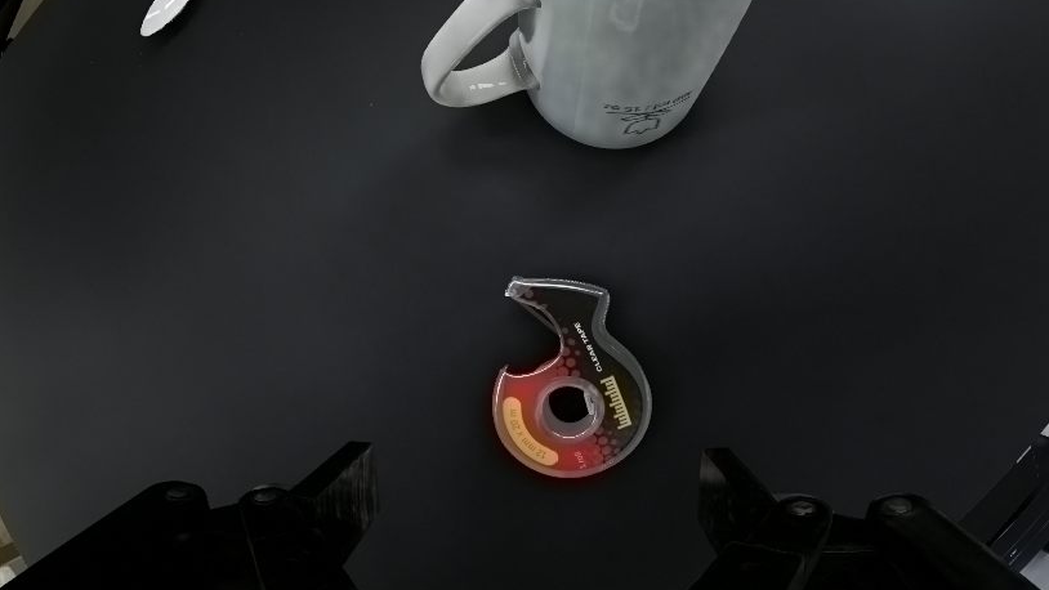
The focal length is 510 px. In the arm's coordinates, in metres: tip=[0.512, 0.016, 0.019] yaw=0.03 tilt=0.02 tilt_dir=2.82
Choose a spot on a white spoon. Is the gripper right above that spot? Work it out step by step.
White spoon: at (160, 8)
Spot straight below the gripper: (544, 398)
Gap right in the picture: about -0.244 m
Gap up in the picture: about 0.214 m
Picture right, in the arm's axes = (cos(yaw), sin(yaw)) = (cos(0.03), sin(0.03)) = (1.000, 0.030)
Picture up, in the arm's axes = (-sin(yaw), cos(yaw)) = (-0.030, 1.000)
Move = gap right * picture right + gap up * picture up = -0.244 * (1.000, 0.030) + 0.214 * (-0.030, 1.000) = (-0.250, 0.207) m
New position = tip + move = (0.512, 0.016) + (-0.250, 0.207) = (0.262, 0.223) m
Length of the move = sqrt((-0.250)^2 + 0.207^2) = 0.325 m
Lined up (within 0.02 m)? 0.325 >= 0.02, so no
